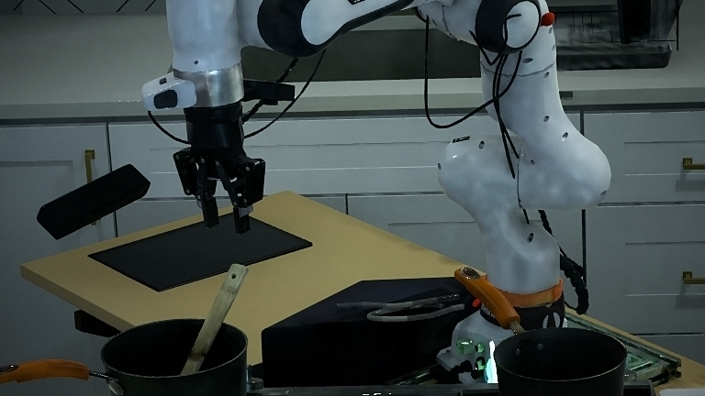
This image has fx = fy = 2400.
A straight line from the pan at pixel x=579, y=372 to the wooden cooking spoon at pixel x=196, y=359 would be 0.50 metres long.
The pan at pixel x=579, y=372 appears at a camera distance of 3.15 metres.
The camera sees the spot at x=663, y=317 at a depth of 4.72 metres.
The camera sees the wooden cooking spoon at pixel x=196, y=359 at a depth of 3.14 metres.
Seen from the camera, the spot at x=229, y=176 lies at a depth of 3.11 metres.
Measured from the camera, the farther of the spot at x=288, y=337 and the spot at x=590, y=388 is the spot at x=288, y=337.
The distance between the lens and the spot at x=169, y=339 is 3.19 metres.
